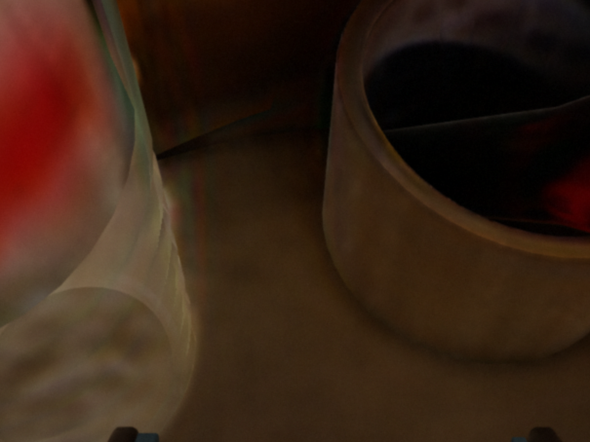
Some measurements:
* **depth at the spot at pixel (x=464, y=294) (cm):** 16.4
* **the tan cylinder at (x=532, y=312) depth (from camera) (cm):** 16.5
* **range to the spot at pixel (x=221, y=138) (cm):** 22.3
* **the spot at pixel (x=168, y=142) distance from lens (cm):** 20.2
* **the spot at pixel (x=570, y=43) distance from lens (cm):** 20.0
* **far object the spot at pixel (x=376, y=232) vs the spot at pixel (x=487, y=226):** spot at pixel (x=376, y=232)
